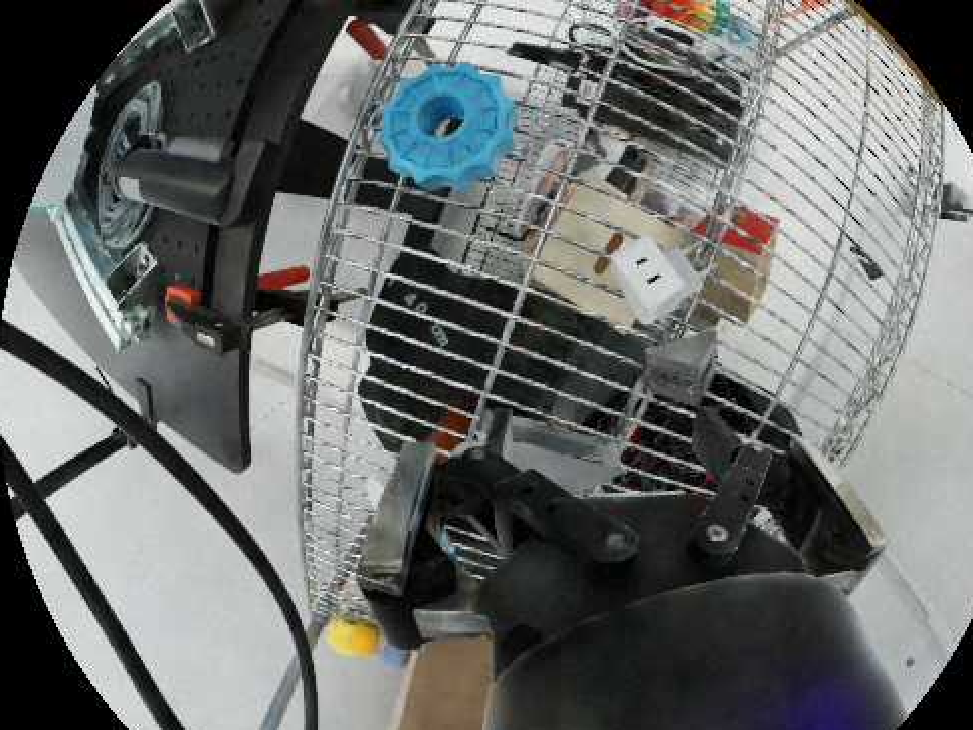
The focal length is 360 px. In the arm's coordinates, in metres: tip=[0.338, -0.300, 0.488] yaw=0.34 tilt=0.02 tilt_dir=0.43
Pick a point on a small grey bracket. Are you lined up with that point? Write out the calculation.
Small grey bracket: at (698, 375)
Spot straight below the gripper: (557, 297)
Offset right in the image ≈ 0.070 m
Offset up in the image ≈ 0.003 m
Image right, in the arm's axes = (cos(yaw), sin(yaw)) = (cos(0.34), sin(0.34)) = (0.943, 0.333)
Image up, in the arm's axes = (-sin(yaw), cos(yaw)) = (-0.333, 0.943)
Move = offset right × image right + offset up × image up = 0.070 × (0.943, 0.333) + 0.003 × (-0.333, 0.943) = (0.065, 0.026) m
Target = tip + move = (0.338, -0.300) + (0.065, 0.026) = (0.403, -0.274) m
Distance to move = √(0.065² + 0.026²) = 0.070 m
Lined up (within 0.02 m)? 0.070 ≥ 0.02, so no
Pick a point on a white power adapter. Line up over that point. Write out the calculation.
White power adapter: at (648, 296)
Spot straight below the gripper: (557, 297)
Offset right in the image ≈ 0.029 m
Offset up in the image ≈ 0.052 m
Image right, in the arm's axes = (cos(yaw), sin(yaw)) = (cos(0.34), sin(0.34)) = (0.943, 0.333)
Image up, in the arm's axes = (-sin(yaw), cos(yaw)) = (-0.333, 0.943)
Move = offset right × image right + offset up × image up = 0.029 × (0.943, 0.333) + 0.052 × (-0.333, 0.943) = (0.010, 0.059) m
Target = tip + move = (0.338, -0.300) + (0.010, 0.059) = (0.348, -0.241) m
Distance to move = √(0.010² + 0.059²) = 0.060 m
Lined up before the move (within 0.02 m)? 0.060 ≥ 0.02, so no
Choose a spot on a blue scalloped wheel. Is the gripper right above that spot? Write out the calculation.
Blue scalloped wheel: at (415, 103)
Spot straight below the gripper: (557, 297)
Offset right in the image ≈ -0.097 m
Offset up in the image ≈ 0.170 m
Image right, in the arm's axes = (cos(yaw), sin(yaw)) = (cos(0.34), sin(0.34)) = (0.943, 0.333)
Image up, in the arm's axes = (-sin(yaw), cos(yaw)) = (-0.333, 0.943)
Move = offset right × image right + offset up × image up = -0.097 × (0.943, 0.333) + 0.170 × (-0.333, 0.943) = (-0.148, 0.128) m
Target = tip + move = (0.338, -0.300) + (-0.148, 0.128) = (0.190, -0.172) m
Distance to move = √((-0.148)² + 0.128²) = 0.196 m
Lined up (within 0.02 m)? 0.196 ≥ 0.02, so no
